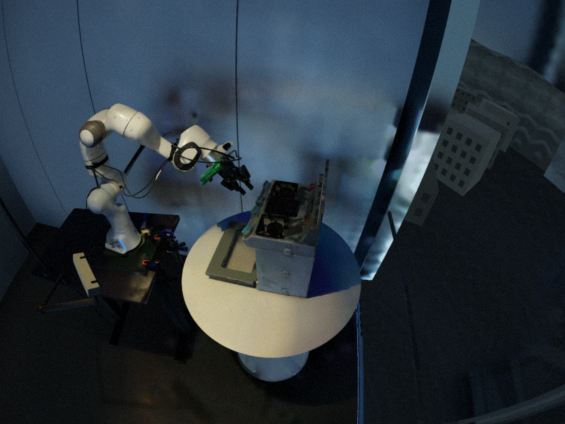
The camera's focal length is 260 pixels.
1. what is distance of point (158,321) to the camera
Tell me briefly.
It's about 6.7 ft away.
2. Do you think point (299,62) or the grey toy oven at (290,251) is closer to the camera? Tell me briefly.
That would be the grey toy oven at (290,251).
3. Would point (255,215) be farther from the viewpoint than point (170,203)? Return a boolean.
false
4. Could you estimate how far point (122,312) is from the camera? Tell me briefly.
6.2 ft.
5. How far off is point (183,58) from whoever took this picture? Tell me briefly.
It's roughly 4.3 ft from the lens.
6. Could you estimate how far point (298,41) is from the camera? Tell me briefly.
About 3.9 ft.
